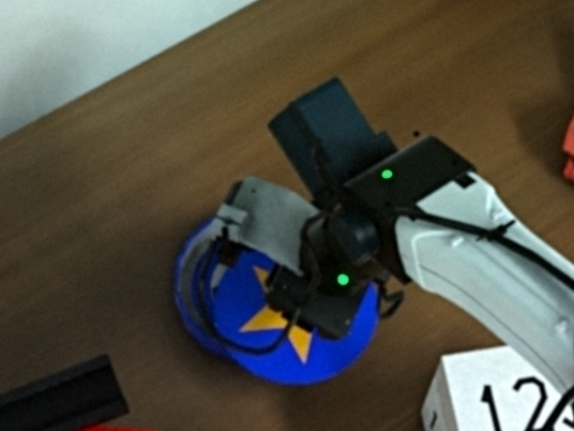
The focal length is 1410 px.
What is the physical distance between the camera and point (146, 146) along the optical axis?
4.066 feet

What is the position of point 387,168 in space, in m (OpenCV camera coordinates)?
(0.062, -0.029, 0.871)

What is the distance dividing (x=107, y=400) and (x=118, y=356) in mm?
139

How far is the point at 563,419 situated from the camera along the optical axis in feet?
3.283

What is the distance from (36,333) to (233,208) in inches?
9.89

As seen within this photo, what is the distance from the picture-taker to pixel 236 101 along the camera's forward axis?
1.262 meters

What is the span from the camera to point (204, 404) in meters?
1.140

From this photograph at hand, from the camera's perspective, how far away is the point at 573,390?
28.09 inches

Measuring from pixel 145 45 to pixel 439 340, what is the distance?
37.0 cm

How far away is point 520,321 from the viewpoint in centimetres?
77.1

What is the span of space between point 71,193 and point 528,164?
0.400 metres

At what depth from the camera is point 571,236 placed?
47.83 inches

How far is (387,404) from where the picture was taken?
1145 millimetres

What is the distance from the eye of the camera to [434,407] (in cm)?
107.6

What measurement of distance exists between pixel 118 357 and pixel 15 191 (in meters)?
0.176

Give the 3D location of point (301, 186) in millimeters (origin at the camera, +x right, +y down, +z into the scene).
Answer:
(13, -26, 1227)

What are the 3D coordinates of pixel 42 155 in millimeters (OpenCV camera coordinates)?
(-211, -52, 1232)
